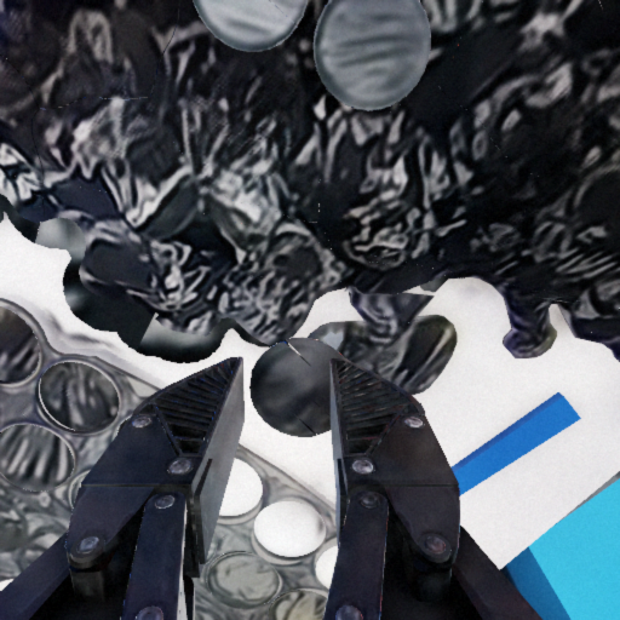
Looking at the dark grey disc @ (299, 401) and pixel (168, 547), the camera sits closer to pixel (168, 547).
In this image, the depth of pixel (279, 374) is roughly 16 cm.
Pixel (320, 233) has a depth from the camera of 18 cm.
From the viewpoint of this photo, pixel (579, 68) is 15 cm away.
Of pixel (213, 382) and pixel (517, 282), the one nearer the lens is pixel (213, 382).
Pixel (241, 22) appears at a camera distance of 15 cm.
